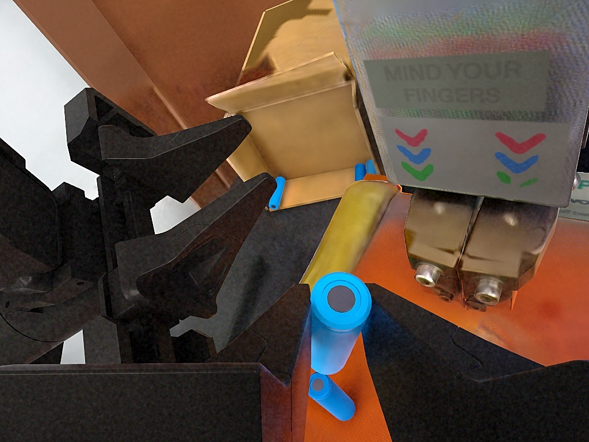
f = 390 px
1. What is the distance between the camera and the surface at (344,168)? Use centimeters. Write numbers in words.
fifty-three centimetres
2. Would you say the surface at (286,380) or the surface at (583,121) is farther from the camera?
the surface at (583,121)
3. I want to know how far the surface at (344,168) is from the surface at (286,380). Use centimeters. Write numbers in words.
forty-nine centimetres
4. Which one's nearer, the surface at (179,311) or the surface at (60,84)?
the surface at (179,311)
5. Does the surface at (45,262) lie beyond 29 centimetres of the camera?
no
6. i need the depth for the surface at (585,44)
Use centimeters. Write numbers in words.
ten centimetres
